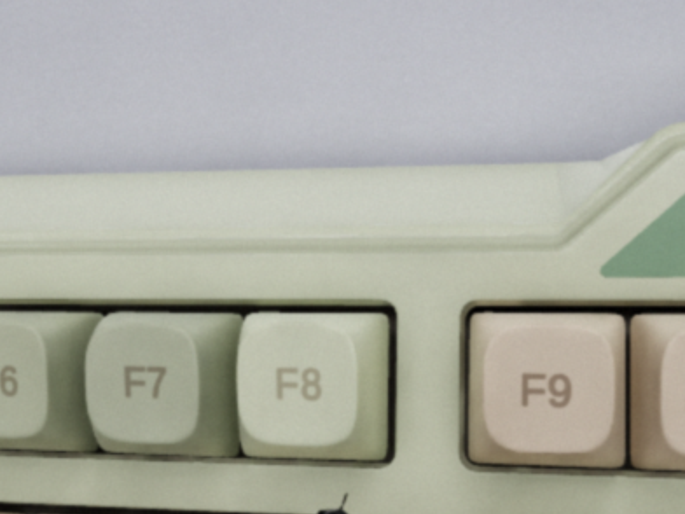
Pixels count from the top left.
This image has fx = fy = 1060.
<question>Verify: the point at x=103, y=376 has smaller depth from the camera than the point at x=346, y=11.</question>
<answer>yes</answer>
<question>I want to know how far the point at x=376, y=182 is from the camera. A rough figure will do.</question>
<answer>0.16 m</answer>
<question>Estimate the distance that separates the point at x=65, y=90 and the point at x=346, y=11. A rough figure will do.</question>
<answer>0.05 m</answer>
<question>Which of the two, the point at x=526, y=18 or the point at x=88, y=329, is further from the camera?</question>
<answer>the point at x=526, y=18</answer>
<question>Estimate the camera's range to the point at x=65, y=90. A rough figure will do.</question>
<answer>0.18 m</answer>
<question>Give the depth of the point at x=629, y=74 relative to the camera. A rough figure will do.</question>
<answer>0.16 m</answer>
